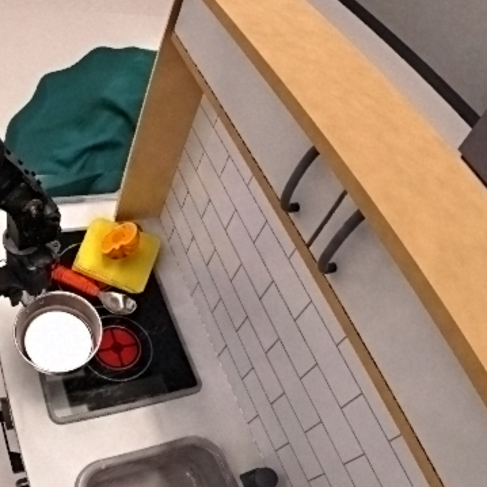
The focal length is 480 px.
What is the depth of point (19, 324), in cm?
47.5
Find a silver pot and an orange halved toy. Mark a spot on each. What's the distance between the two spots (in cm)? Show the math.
Silver pot: at (72, 333), depth ≈ 50.6 cm
Orange halved toy: at (120, 246), depth ≈ 62.3 cm
Gap in the image plane ≈ 9.2 cm
Depth gap = 62.3 − 50.6 = 11.7 cm
Straight-line distance = √(gap in the image plane² + depth gap²) = √(9.2² + 11.7²) = 14.9 cm
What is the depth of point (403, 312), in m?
0.253
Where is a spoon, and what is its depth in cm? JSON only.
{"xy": [120, 300], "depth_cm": 61.0}
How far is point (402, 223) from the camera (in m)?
0.217
